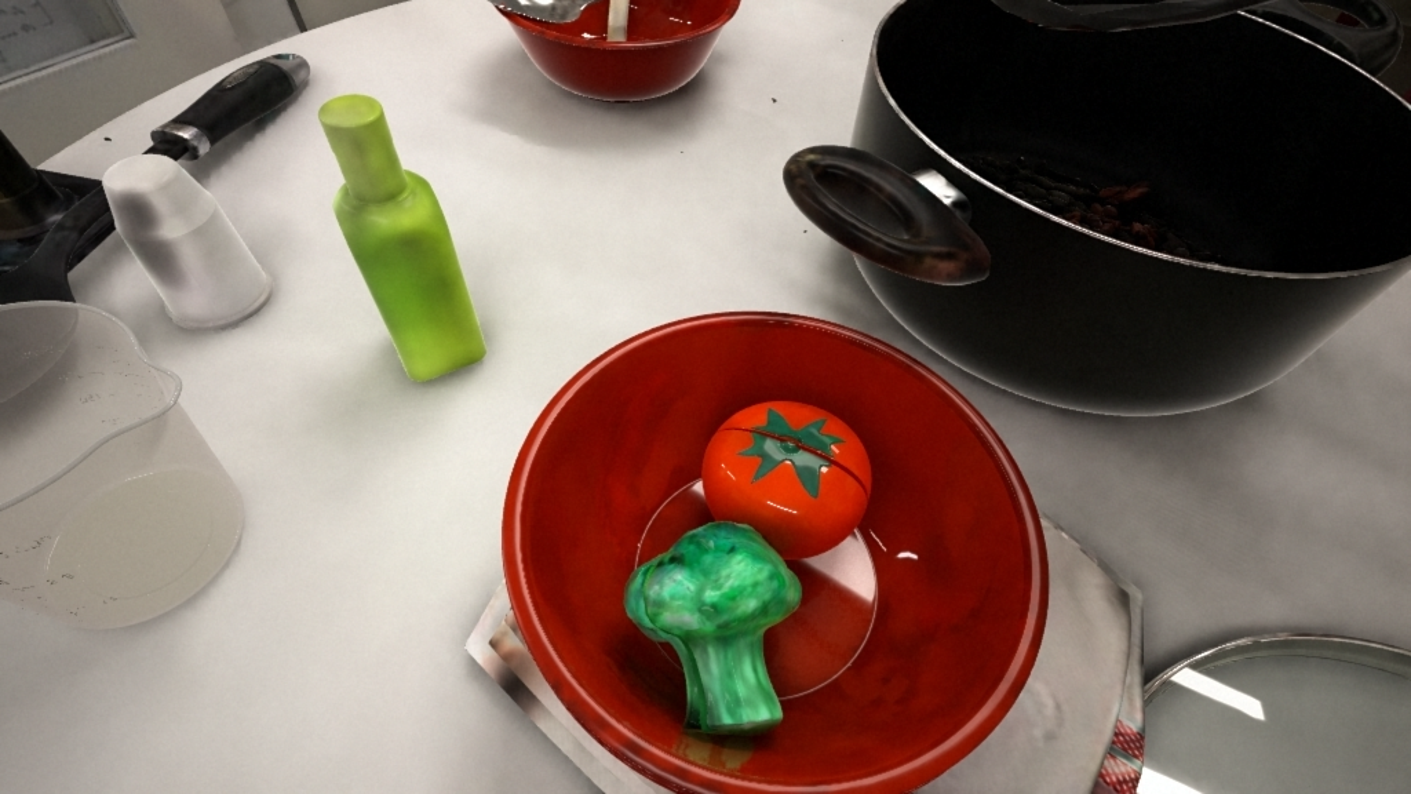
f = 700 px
Before I do anything, I need to know how wide the green bottle at (x=430, y=334) is. (Unit: millimeters) -> It measures about 36 mm.
Measure the width of the small container at (x=175, y=208) from the image. (Unit: millimeters) -> Probably around 41 mm.
I'd like to know which is nearer the camera: the green broccoli toy at (x=699, y=721) or the black serving spoon at (x=283, y=76). -> The closer one is the green broccoli toy.
Could you tell me how long the green bottle at (x=430, y=334) is in the real world in millimeters? -> 121 mm, roughly.
